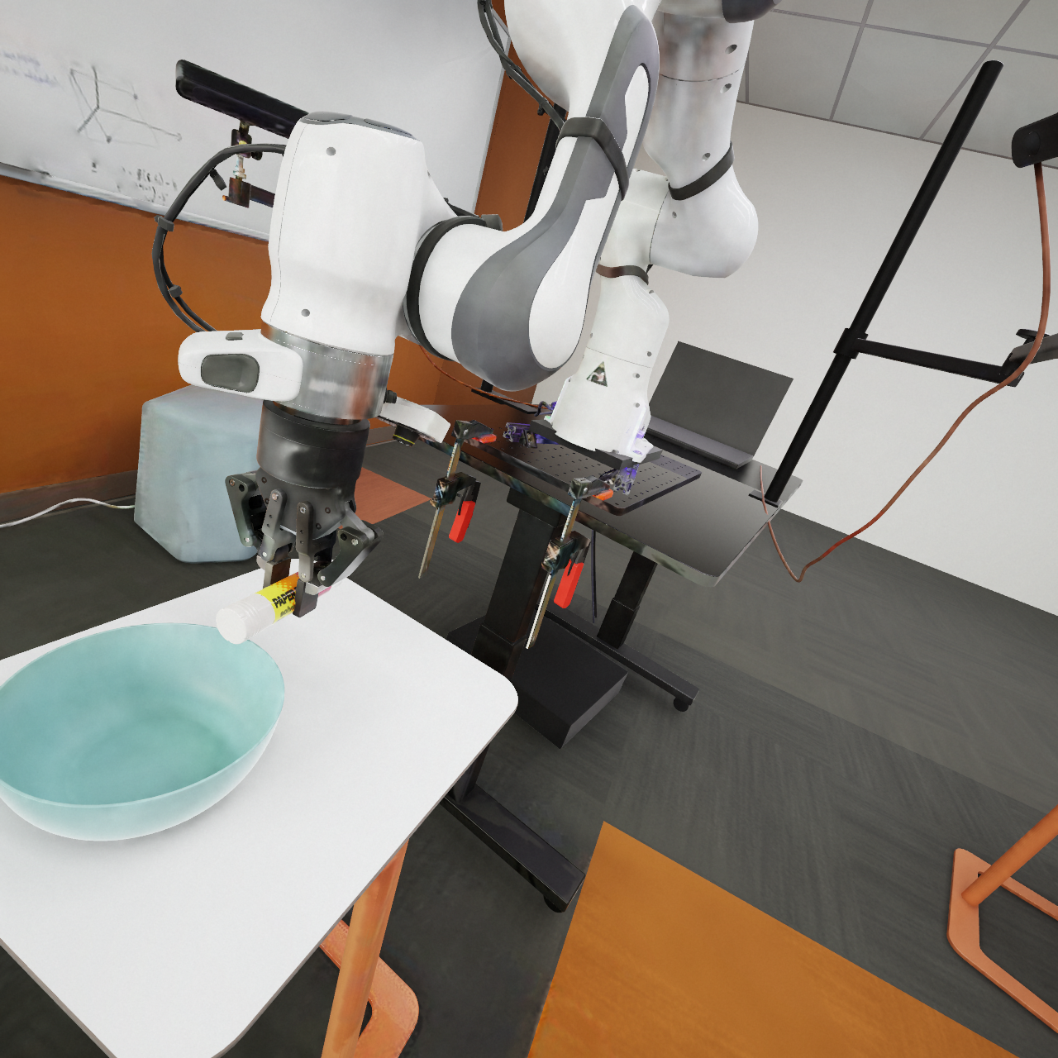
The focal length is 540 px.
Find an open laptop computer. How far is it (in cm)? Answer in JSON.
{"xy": [703, 393], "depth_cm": 155.3}
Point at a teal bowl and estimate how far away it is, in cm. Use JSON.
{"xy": [78, 749], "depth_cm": 39.3}
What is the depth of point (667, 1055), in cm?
87.0
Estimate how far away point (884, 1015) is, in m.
1.031
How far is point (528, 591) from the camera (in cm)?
88.0
